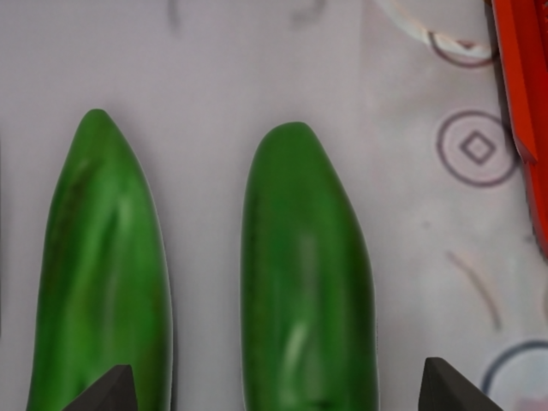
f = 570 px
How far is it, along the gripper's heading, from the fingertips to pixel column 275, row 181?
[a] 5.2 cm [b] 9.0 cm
[b] 9.0 cm
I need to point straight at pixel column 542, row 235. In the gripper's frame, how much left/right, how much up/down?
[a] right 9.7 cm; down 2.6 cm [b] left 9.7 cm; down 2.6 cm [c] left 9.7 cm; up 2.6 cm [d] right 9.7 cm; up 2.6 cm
[a] right 9.7 cm; down 2.6 cm
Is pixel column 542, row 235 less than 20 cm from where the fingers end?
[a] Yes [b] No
[a] Yes
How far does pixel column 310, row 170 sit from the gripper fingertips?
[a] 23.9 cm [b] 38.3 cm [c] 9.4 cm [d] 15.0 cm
[c] 9.4 cm
